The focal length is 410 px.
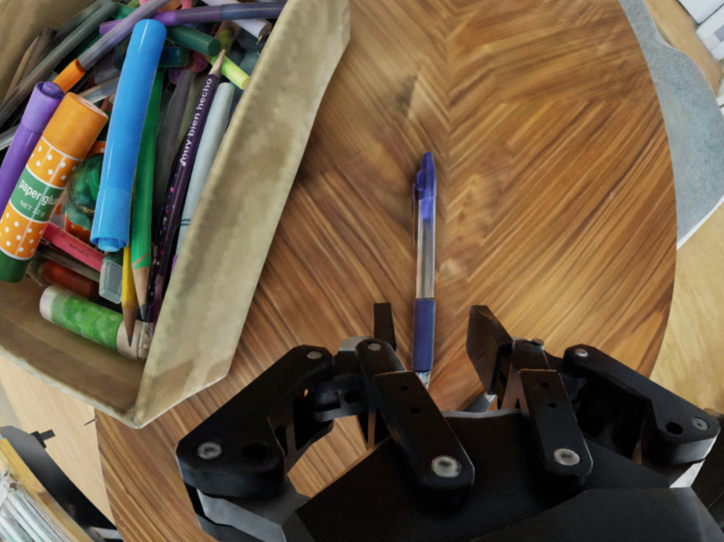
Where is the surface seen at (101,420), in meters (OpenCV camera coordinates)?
(-0.178, 0.103, 0.227)

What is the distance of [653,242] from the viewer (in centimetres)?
23.3

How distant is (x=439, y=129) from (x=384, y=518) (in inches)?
8.72

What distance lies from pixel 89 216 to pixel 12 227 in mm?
49

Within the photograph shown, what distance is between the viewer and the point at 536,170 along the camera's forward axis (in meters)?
0.235

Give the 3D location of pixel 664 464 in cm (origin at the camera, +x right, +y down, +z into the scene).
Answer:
(7.5, 4.9, 7.4)

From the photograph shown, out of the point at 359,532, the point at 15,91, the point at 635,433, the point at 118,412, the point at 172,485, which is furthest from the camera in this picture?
the point at 172,485

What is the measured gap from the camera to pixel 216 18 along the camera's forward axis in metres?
0.172

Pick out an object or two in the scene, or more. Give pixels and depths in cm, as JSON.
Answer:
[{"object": "orange-capped pen", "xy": [110, 38], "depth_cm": 16.0}, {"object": "orange glue stick", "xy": [33, 213], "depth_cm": 15.6}, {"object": "patterned pencil", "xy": [196, 133], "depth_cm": 17.5}, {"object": "grey pen", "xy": [177, 112], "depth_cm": 17.7}, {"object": "pink writing implement", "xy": [79, 249], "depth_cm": 17.6}]

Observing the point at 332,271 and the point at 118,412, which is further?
the point at 332,271

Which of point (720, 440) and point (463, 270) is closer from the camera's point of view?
point (463, 270)

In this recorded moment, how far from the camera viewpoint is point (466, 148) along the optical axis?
236mm

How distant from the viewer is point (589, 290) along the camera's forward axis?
0.759 feet

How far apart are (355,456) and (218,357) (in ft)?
0.329

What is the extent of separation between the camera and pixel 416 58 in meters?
0.240

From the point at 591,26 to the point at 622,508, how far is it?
13.16 inches

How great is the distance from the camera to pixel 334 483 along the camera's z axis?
73 millimetres

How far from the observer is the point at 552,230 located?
0.766ft
